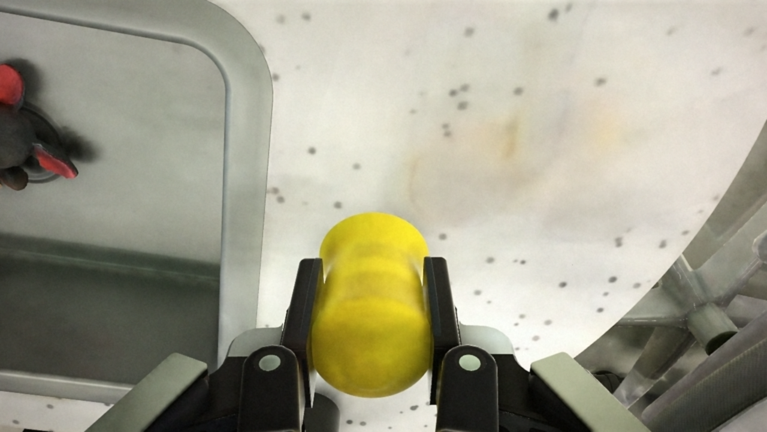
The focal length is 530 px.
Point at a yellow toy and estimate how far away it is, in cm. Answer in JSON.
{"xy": [391, 326], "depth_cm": 12.7}
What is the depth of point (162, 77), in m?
0.24
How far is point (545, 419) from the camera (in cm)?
10.8
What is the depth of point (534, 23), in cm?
16.3
